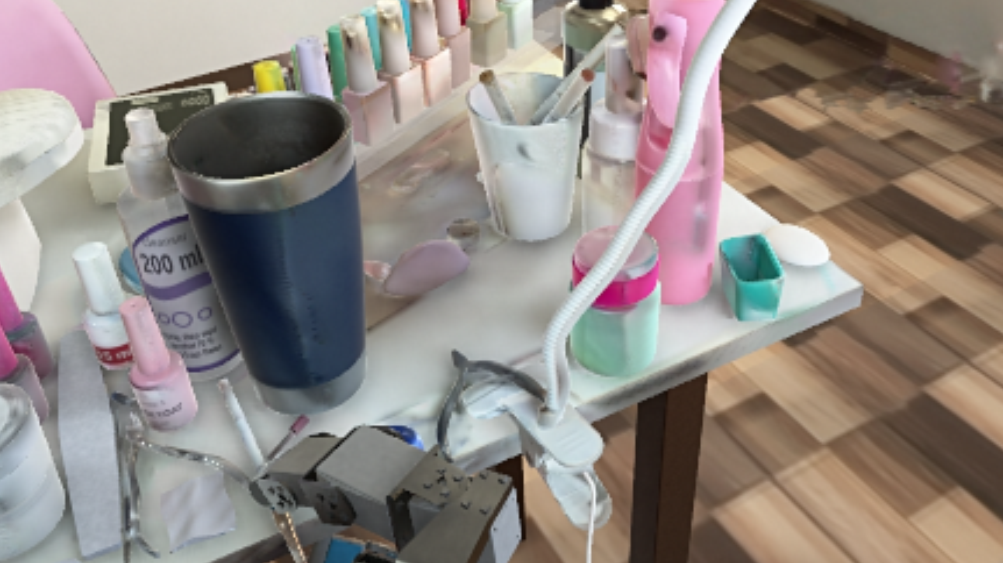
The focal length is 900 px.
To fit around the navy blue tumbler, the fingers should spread 80 mm.
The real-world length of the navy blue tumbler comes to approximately 182 mm.
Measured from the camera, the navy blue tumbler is 425 mm away.
